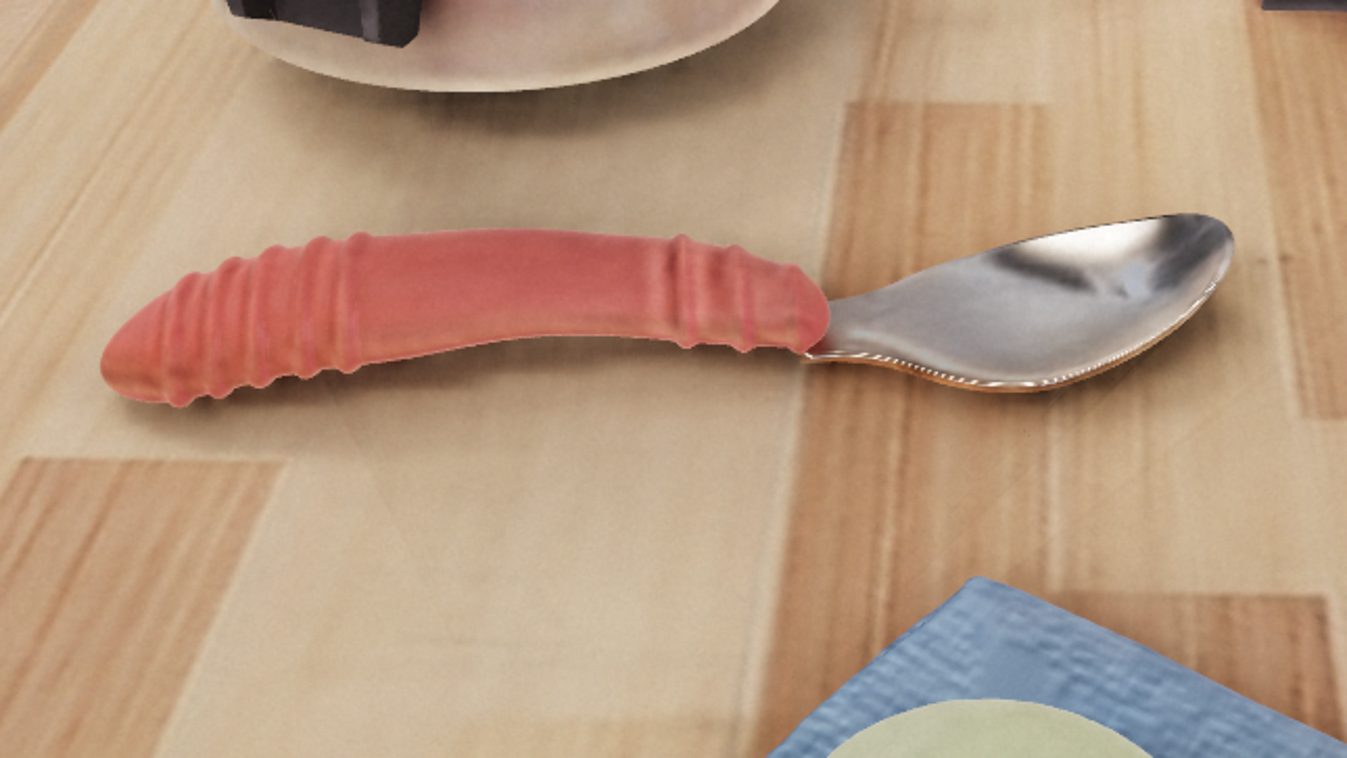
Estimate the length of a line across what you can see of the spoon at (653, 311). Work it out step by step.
Physical size ≈ 13.1 cm
Edge pixels: (125, 323), (1206, 300)
Size in pixels = √((1206 - 125)² + (323 - 300)²) = 1081 px
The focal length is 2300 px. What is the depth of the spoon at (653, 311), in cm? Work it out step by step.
Distance from the camera = focal length × physical size / size in pixels = 2300 × 13.1 / 1081 = 27.9 cm
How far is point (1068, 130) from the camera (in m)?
0.338
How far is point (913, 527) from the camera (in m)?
0.263
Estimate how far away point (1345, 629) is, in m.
0.249
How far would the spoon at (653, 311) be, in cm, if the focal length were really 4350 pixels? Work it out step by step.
Distance from the camera = focal length × physical size / size in pixels = 4350 × 13.1 / 1081 = 52.7 cm
